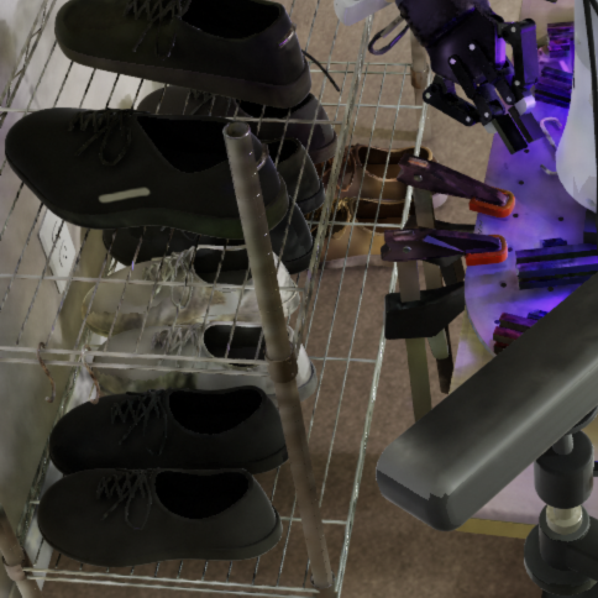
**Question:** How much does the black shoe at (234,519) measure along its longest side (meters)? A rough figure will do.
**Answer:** 0.3 m.

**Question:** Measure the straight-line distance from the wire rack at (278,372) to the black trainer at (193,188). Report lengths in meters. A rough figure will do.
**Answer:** 0.2 m.

